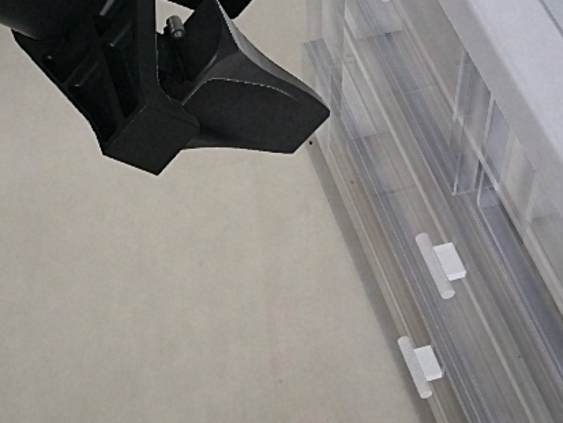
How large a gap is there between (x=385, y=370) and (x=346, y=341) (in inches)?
0.91

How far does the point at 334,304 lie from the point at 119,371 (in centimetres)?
10.7

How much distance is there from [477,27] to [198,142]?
9.3cm

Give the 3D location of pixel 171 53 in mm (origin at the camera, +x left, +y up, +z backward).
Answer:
(32, 46, -351)

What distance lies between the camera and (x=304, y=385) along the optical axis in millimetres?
553

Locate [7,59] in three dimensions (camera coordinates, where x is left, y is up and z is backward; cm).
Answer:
(15.7, 8.7, -68.8)

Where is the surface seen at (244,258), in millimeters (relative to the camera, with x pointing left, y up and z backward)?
(18, -23, -598)

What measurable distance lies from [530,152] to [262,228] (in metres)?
0.28

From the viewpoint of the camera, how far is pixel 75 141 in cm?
64.8

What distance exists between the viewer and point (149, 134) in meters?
0.32

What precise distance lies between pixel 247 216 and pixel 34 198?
4.38 inches

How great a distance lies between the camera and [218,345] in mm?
567

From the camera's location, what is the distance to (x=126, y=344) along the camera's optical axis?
1.862ft

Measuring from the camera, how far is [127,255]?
600 millimetres

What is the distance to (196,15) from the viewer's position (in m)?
0.35

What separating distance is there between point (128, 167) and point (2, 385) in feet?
0.46

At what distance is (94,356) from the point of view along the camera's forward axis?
56.4 centimetres

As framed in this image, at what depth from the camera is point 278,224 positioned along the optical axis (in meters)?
0.61
